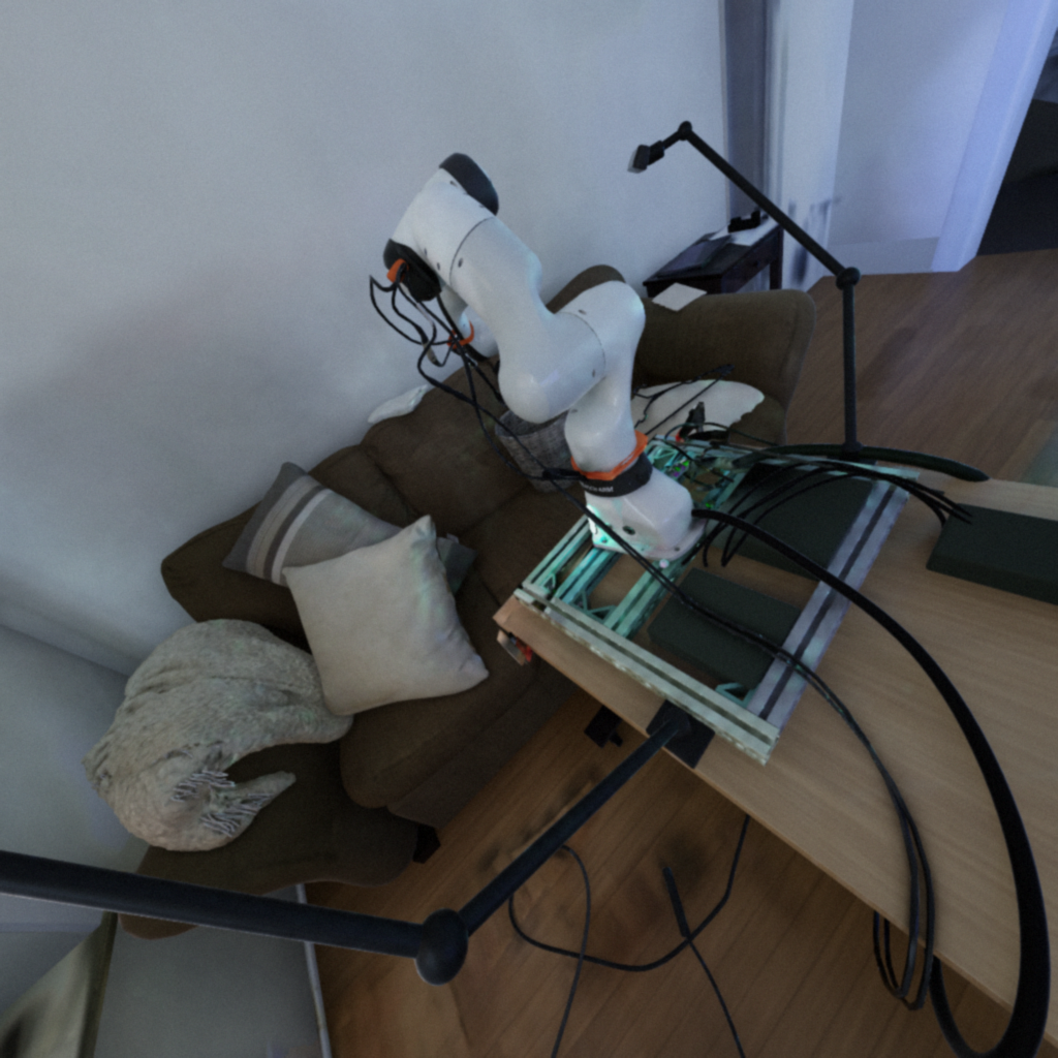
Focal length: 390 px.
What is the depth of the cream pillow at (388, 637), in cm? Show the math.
True size ≈ 39.9 cm
Edges: (356, 549), (411, 699)
Size in pixels = √((411 − 356)² + (699 − 549)²) = 160 px
Depth = focal length × true size ÷ size in pixels = 390 × 39.9 ÷ 160 = 97.3 cm
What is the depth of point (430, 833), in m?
1.197
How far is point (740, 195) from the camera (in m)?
2.148
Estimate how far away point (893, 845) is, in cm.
38.6
